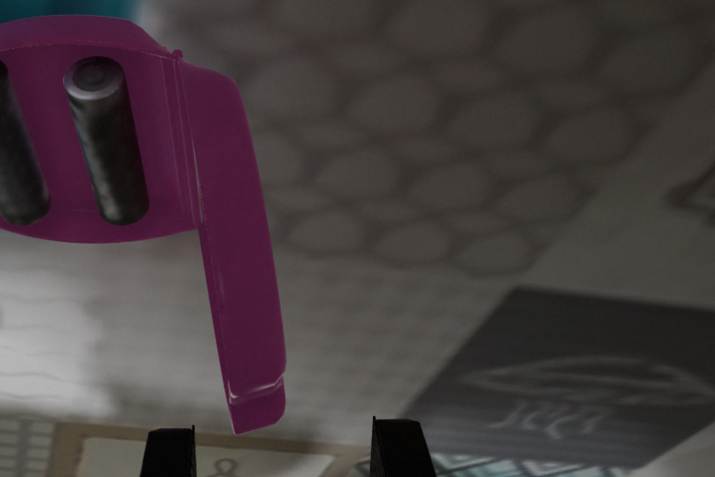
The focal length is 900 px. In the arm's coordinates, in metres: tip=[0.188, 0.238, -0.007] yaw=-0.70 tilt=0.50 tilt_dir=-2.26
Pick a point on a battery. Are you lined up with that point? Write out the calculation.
Battery: at (113, 189)
Where the gripper would land: (280, 393)
Error right in the picture ≈ -0.039 m
Error up in the picture ≈ -0.002 m
Picture right, in the arm's axes = (cos(yaw), sin(yaw)) = (cos(-0.70), sin(-0.70)) = (0.765, -0.644)
Picture up, in the arm's axes = (-sin(yaw), cos(yaw)) = (0.644, 0.765)
Move = error right × picture right + error up × picture up = -0.039 × (0.765, -0.644) + (-0.002) × (0.644, 0.765) = (-0.031, 0.024) m
Target = tip + move = (0.188, 0.238) + (-0.031, 0.024) = (0.157, 0.262) m
Length of the move = √((-0.031)² + 0.024²) = 0.039 m
Lined up (within 0.02 m)? 0.039 ≥ 0.02, so no
